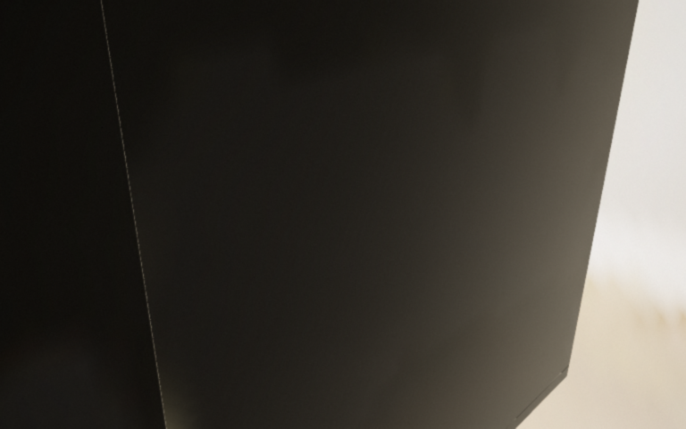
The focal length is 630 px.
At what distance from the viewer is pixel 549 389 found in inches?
84.97

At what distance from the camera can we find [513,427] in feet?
6.571

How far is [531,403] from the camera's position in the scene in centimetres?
206.0

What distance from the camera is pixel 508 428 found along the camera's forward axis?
1975 mm

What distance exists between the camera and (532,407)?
6.835ft
